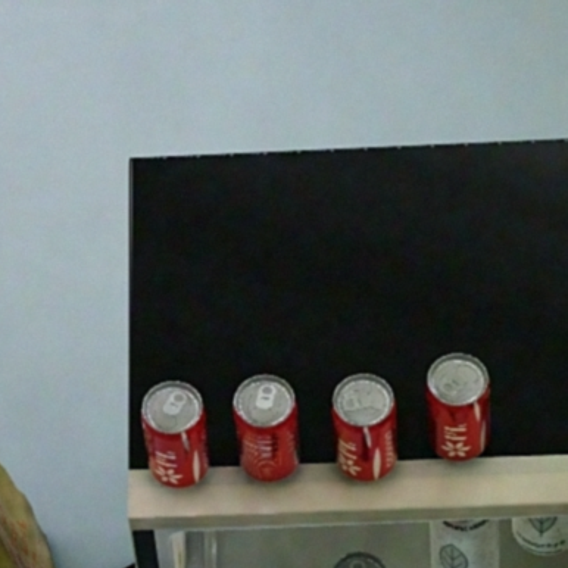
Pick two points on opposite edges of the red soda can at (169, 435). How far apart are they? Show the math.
Real size ≈ 5.7 cm
Opposite edges: (144, 439), (207, 430)
Size in the image = √((207 - 144)² + (439 - 430)²) = 64 px
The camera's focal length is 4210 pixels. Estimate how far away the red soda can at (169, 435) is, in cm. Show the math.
Depth = focal length × real size / size in the image = 4210 × 5.7 / 64 = 375.0 cm
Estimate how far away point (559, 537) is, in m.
4.111
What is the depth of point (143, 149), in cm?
495.7
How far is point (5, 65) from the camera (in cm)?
504.3
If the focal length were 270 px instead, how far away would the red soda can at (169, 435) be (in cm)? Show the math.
Depth = focal length × real size / size in the image = 270 × 5.7 / 64 = 24.0 cm
